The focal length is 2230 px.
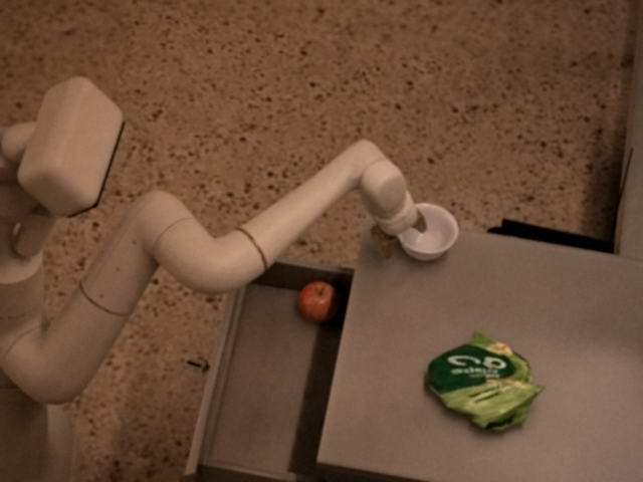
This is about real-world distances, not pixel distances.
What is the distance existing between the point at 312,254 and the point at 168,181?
411 mm

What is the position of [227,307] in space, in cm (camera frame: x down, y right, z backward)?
(13.2, -18.6, -441.3)

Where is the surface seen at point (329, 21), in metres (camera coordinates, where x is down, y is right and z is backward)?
(-0.574, 0.020, -5.832)

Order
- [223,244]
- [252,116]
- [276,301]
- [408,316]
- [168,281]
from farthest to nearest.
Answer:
[252,116], [168,281], [276,301], [408,316], [223,244]

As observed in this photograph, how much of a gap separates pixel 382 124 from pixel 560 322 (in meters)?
1.449

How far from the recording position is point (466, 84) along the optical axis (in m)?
5.728

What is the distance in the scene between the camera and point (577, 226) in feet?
17.913

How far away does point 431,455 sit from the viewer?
4067 millimetres

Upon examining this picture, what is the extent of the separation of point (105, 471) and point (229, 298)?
2.280 feet

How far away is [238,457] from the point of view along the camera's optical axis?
4.303 meters

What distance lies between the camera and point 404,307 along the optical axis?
4273 millimetres

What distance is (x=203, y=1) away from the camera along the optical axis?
19.170 feet

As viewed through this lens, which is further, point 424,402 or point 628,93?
point 628,93

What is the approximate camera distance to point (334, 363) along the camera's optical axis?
4.459 metres

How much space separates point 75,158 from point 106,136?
0.101m

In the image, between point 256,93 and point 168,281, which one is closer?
point 168,281

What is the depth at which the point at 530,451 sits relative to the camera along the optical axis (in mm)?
4089

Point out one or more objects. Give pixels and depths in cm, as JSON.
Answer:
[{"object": "green chip bag", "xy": [491, 377], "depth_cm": 411.6}, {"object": "red apple", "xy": [322, 308], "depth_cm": 446.6}]
